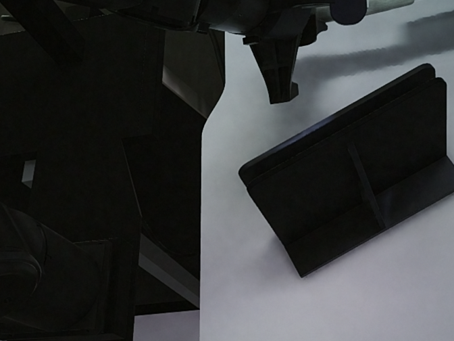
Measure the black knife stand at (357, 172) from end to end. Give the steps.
True size: about 15.8 cm
Endpoints: (268, 223), (446, 122)
Apparent size = sqrt((446 - 268)^2 + (223 - 122)^2) = 205 px
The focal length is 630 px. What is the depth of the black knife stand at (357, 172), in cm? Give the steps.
Distance from the camera = focal length * true size / apparent size = 630 * 15.8 / 205 = 48.6 cm
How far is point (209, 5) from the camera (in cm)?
38.0
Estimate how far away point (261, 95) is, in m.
0.614
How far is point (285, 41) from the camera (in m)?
0.490
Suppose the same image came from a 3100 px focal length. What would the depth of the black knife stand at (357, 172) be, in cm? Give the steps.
Distance from the camera = focal length * true size / apparent size = 3100 * 15.8 / 205 = 238.9 cm
